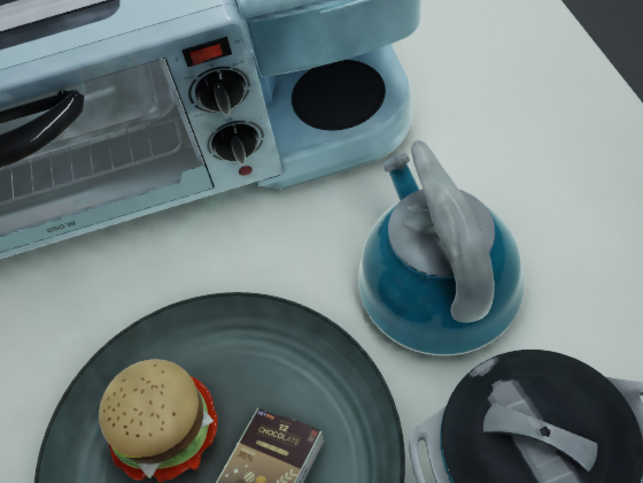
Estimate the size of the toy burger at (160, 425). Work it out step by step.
Real size ~ 8.0 cm
Edges: (137, 362), (179, 474)
Size in the image = sqrt((179 - 137)**2 + (474 - 362)**2) = 120 px
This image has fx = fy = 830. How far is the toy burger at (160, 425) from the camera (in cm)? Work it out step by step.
Distance = focal length * real size / size in the image = 830 * 8.0 / 120 = 55.3 cm
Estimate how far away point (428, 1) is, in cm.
81.8
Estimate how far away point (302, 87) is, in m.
0.713
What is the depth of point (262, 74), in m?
0.594
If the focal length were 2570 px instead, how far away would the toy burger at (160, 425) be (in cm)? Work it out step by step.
Distance = focal length * real size / size in the image = 2570 * 8.0 / 120 = 171.3 cm
